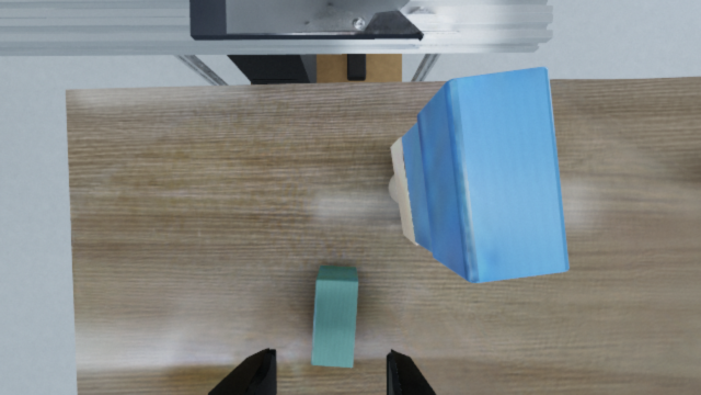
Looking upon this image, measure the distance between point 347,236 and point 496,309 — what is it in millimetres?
139

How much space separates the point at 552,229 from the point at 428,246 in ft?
0.151

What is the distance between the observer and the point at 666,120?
180 mm

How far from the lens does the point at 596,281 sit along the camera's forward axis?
0.183 meters

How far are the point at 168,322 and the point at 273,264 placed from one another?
3.98 inches

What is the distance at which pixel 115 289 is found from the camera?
184mm

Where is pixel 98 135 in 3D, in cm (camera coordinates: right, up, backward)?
(-20.9, 5.1, -18.2)

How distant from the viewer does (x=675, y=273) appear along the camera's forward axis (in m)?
0.182

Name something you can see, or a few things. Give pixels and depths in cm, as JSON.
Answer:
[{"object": "green block", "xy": [331, 326], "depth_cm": 15.3}, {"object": "natural wood rectangular block", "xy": [403, 204], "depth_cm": 13.6}, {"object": "blue block", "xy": [489, 162], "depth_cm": 6.3}]

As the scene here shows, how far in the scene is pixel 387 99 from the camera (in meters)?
0.181

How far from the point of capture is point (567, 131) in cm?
18.1

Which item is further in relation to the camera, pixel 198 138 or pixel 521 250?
pixel 198 138

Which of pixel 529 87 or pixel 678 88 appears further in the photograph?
pixel 678 88

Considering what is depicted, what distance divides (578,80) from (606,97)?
2.6cm

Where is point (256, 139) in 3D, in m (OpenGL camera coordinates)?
(-0.078, 0.048, -0.182)

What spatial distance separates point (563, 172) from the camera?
7.14 inches

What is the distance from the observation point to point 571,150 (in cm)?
18.1
